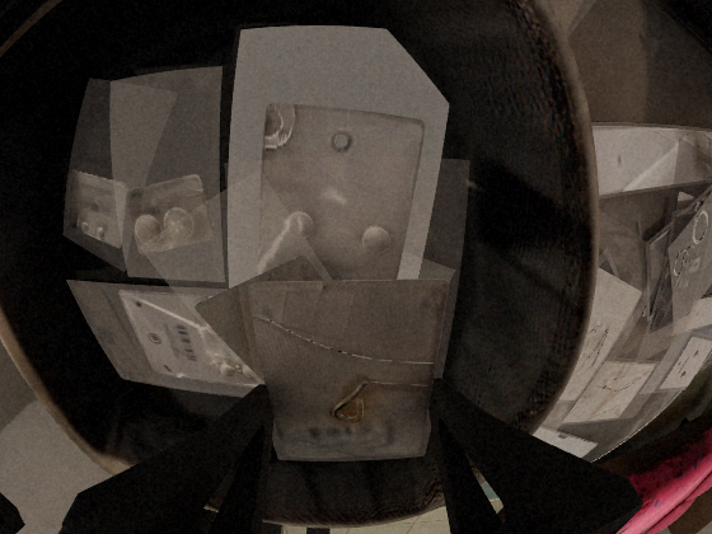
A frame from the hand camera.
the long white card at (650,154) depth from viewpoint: 0.109 metres.
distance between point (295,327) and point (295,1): 0.114 metres.
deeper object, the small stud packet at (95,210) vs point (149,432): Point (149,432).
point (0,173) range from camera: 0.076 metres.
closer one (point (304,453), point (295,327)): Point (295,327).
